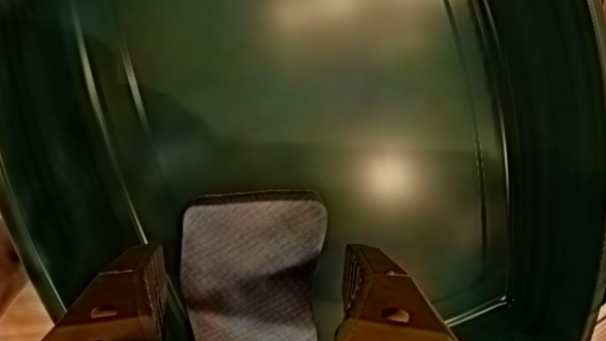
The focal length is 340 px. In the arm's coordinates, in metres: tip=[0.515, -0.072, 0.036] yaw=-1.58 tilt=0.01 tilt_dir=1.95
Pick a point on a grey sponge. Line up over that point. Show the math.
Grey sponge: pixel (228, 264)
Where the gripper would land: (257, 254)
Error right in the picture ≈ -0.014 m
Error up in the picture ≈ -0.006 m
Picture right, in the arm's axes = (cos(yaw), sin(yaw)) = (cos(-1.58), sin(-1.58)) = (-0.009, -1.000)
Picture up, in the arm's axes = (-sin(yaw), cos(yaw)) = (1.000, -0.009)
Move = error right · picture right + error up · picture up = -0.014 · (-0.009, -1.000) + (-0.006) · (1.000, -0.009) = (-0.006, 0.014) m
Target = tip + move = (0.515, -0.072) + (-0.006, 0.014) = (0.509, -0.058) m
Length of the move = √((-0.006)² + 0.014²) = 0.015 m
Lined up before the move (within 0.02 m)? 0.015 < 0.02, so yes
